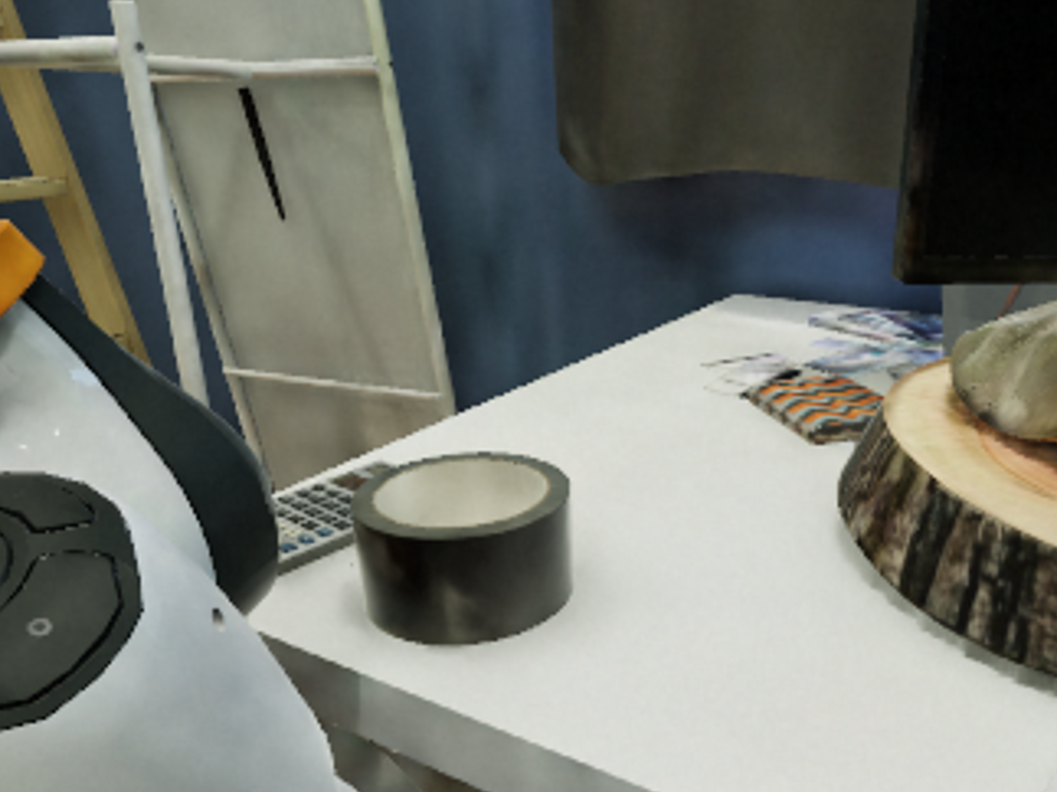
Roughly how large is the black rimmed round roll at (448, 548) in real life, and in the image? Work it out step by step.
Physical size ≈ 9.2 cm
Opposite edges: (357, 552), (572, 544)
Size in pixels = √((572 - 357)² + (552 - 544)²) = 215 px
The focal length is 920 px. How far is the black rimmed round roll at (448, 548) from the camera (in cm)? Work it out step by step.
Depth = focal length · physical size / size in pixels = 920 · 9.2 / 215 = 39.4 cm
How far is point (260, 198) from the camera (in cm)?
116.0
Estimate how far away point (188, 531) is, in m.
0.271
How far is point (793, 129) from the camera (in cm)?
83.7
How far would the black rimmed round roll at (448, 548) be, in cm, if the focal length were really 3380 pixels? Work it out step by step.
Depth = focal length · physical size / size in pixels = 3380 · 9.2 / 215 = 144.6 cm
